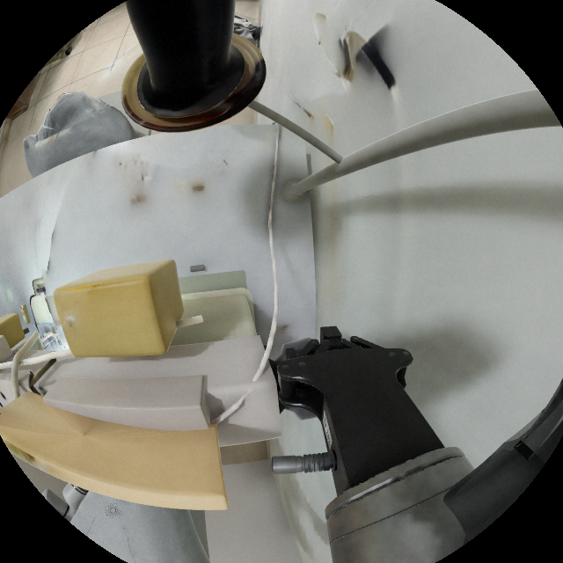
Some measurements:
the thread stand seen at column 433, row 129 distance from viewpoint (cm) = 7.5
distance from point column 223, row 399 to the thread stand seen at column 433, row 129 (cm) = 21.1
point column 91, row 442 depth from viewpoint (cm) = 7.5
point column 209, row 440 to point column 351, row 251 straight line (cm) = 24.4
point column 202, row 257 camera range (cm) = 32.0
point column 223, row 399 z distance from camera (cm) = 13.9
